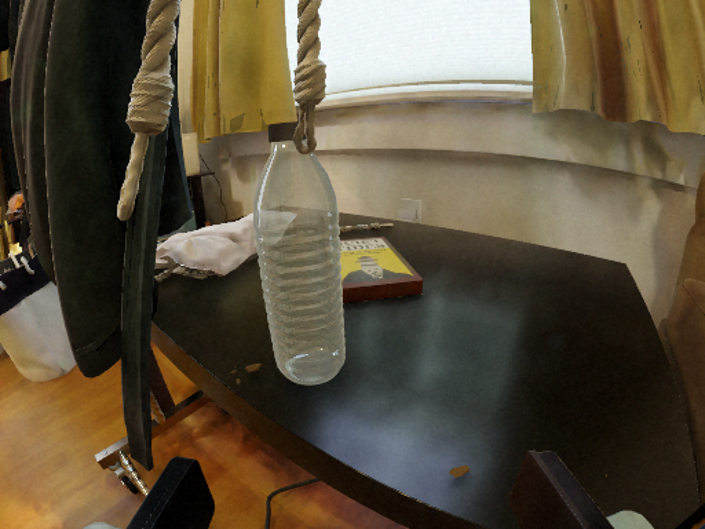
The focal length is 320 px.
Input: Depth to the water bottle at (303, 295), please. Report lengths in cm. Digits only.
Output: 21.2
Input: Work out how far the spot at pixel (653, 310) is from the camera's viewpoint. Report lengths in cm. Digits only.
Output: 70.3
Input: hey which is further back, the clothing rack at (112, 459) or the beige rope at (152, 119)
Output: clothing rack
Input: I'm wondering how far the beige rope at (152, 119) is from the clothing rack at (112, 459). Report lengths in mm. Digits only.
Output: 731
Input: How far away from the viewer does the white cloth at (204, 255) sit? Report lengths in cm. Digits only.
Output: 43.4
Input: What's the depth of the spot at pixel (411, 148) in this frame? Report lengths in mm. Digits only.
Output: 1004
